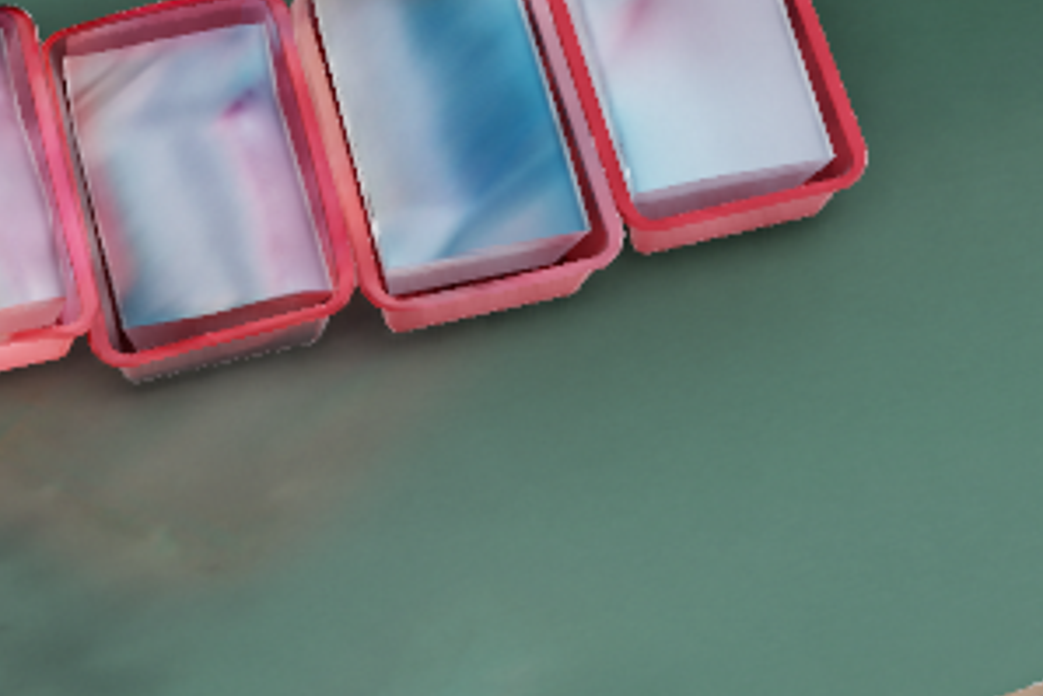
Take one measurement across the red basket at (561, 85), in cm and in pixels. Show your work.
Actual span ~ 15.5 cm
Edges: (329, 166), (579, 101)
Apparent span = sqrt((579 - 329)**2 + (166 - 101)**2) = 258 px
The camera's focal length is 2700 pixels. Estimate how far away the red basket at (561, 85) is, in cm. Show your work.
Distance = focal length * actual span / apparent span = 2700 * 15.5 / 258 = 162.2 cm
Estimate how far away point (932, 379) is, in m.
1.605
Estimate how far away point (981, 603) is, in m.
1.546
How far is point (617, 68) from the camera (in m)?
1.607
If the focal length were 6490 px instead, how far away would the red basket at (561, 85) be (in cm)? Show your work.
Distance = focal length * actual span / apparent span = 6490 * 15.5 / 258 = 389.9 cm
